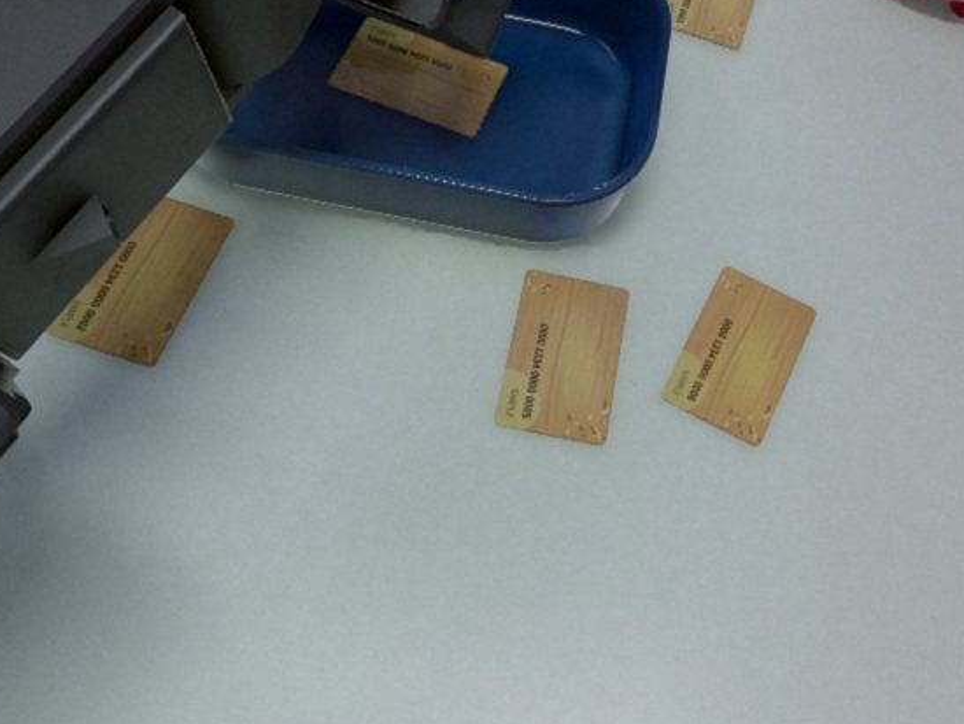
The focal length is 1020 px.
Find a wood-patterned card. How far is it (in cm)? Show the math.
Pixel: (744, 397)
Endpoints: (691, 331), (788, 379)
Apparent size = √((788 − 691)² + (379 − 331)²) = 108 px
True size ≈ 5.5 cm
Distance from the camera = focal length × true size ÷ apparent size = 1020 × 5.5 ÷ 108 = 51.9 cm
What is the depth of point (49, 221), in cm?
27.5
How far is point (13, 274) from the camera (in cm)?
27.5
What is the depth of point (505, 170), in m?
0.552
